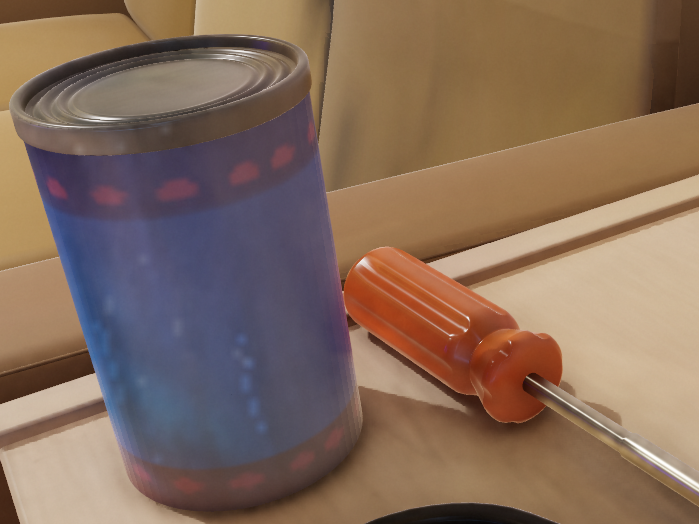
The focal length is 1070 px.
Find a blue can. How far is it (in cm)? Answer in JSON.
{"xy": [197, 269], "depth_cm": 26.2}
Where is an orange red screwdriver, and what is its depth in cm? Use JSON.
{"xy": [483, 358], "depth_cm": 31.6}
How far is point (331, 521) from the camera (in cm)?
29.3
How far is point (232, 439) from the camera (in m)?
0.288
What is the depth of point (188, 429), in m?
0.285
